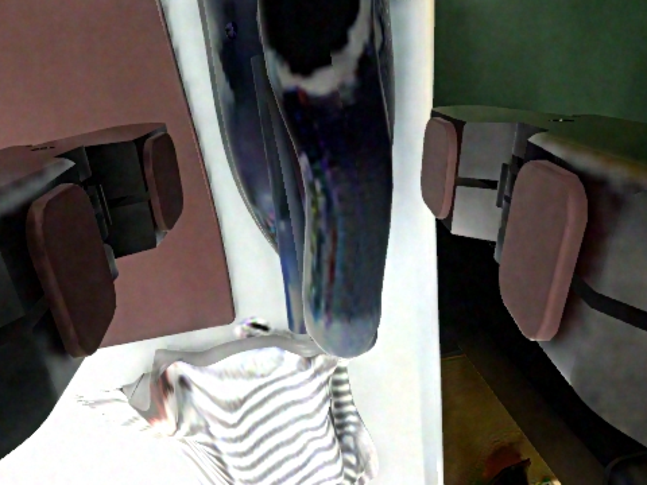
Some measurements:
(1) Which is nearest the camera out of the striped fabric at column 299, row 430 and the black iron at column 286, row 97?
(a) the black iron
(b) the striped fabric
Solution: (a)
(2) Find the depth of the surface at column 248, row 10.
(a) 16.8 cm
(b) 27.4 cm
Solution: (a)
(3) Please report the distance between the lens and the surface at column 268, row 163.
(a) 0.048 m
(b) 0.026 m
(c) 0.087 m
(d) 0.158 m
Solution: (d)
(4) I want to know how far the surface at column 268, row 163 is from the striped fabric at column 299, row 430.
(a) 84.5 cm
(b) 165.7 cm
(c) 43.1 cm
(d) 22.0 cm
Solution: (d)
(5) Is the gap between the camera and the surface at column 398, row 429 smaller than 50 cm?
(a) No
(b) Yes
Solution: (b)
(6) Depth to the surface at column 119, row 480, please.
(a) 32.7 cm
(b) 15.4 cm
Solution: (a)
